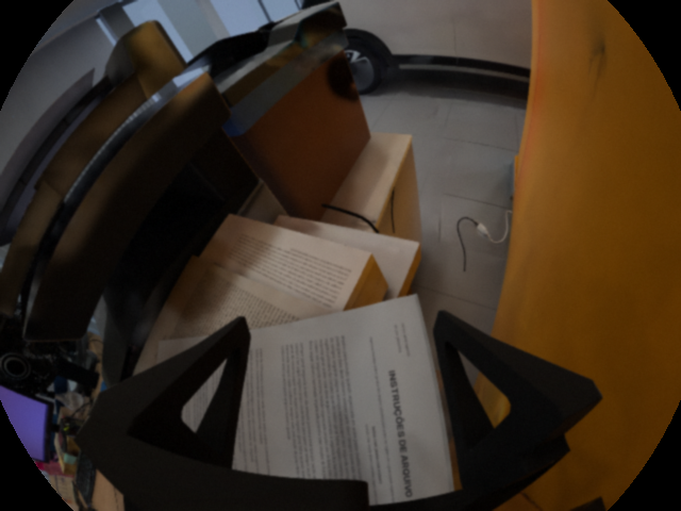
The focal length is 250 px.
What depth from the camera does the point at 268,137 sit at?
1.440 feet

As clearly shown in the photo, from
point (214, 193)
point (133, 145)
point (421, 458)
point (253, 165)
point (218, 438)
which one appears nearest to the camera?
point (218, 438)

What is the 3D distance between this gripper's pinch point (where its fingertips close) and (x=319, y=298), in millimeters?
112

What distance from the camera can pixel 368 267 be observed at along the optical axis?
231 millimetres

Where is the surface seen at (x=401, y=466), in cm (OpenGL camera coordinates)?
(4.0, -13.8, -12.3)

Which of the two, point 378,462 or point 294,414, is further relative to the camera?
point 294,414

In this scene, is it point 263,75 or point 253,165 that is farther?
point 253,165

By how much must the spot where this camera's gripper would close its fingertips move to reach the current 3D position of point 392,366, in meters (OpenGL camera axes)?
(0.035, -0.044, -0.049)

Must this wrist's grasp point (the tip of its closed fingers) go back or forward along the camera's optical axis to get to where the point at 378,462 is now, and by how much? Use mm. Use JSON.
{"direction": "forward", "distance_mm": 18}

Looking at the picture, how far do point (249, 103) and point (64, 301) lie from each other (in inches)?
15.44

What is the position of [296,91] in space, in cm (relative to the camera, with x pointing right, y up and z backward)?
(-9.3, 34.6, -45.5)

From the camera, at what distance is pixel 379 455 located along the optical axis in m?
0.133

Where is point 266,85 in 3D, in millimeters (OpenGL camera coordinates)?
(-134, 307, -377)

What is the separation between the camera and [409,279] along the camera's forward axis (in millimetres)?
310

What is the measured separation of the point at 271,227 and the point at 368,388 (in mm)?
203

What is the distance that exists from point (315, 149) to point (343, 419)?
1.828ft

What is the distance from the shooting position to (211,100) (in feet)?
0.714

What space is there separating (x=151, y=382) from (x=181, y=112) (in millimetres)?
253

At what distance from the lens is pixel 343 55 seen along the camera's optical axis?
537 millimetres

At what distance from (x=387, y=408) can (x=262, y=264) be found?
187mm

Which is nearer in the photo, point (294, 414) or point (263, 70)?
point (294, 414)

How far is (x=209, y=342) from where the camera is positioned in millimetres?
80

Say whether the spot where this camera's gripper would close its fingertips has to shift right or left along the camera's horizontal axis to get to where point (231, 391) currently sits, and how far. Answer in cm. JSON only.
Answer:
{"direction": "left", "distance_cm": 4.6}

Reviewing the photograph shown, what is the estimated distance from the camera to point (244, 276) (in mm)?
262

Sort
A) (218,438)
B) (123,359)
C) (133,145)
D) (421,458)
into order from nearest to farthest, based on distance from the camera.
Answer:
(218,438) → (421,458) → (133,145) → (123,359)

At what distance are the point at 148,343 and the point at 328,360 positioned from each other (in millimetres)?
256

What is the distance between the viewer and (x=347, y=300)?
213 mm
